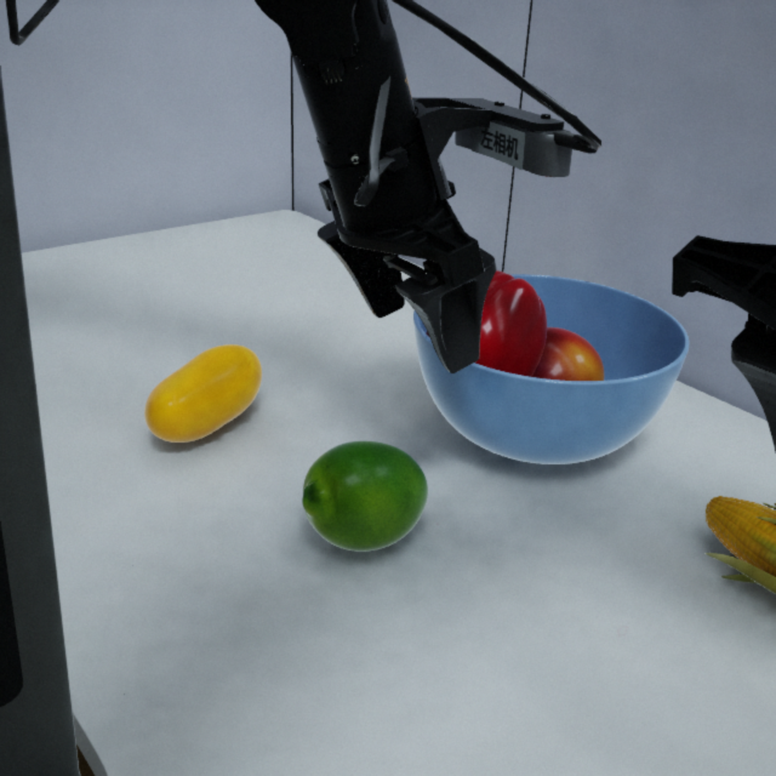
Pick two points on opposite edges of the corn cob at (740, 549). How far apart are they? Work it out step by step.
Real size: about 5.3 cm
Edges: (740, 581), (742, 499)
Size in the image = sqrt((742 - 740)^2 + (581 - 499)^2) = 82 px
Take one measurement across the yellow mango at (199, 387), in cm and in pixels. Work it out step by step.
Real size: about 5.3 cm
Edges: (184, 365), (224, 424)
Size in the image = sqrt((224 - 184)^2 + (424 - 365)^2) = 71 px
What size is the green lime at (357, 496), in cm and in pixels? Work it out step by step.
Real size: about 8.0 cm
Edges: (303, 496), (428, 496)
Size in the image = 428 - 303 = 125 px
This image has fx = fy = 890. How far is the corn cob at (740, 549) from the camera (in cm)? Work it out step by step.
Distance = focal length * real size / size in the image = 890 * 5.3 / 82 = 57.5 cm
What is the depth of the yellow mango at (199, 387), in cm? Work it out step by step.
Distance = focal length * real size / size in the image = 890 * 5.3 / 71 = 66.4 cm
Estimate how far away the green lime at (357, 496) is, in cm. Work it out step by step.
Distance = focal length * real size / size in the image = 890 * 8.0 / 125 = 57.0 cm
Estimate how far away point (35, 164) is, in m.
1.003
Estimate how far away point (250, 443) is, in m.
0.677
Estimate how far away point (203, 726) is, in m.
0.438
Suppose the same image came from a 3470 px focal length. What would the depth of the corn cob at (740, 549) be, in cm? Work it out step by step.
Distance = focal length * real size / size in the image = 3470 * 5.3 / 82 = 224.3 cm
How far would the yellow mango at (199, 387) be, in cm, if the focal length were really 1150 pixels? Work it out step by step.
Distance = focal length * real size / size in the image = 1150 * 5.3 / 71 = 85.8 cm
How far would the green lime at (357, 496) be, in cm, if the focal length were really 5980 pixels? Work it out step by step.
Distance = focal length * real size / size in the image = 5980 * 8.0 / 125 = 382.7 cm
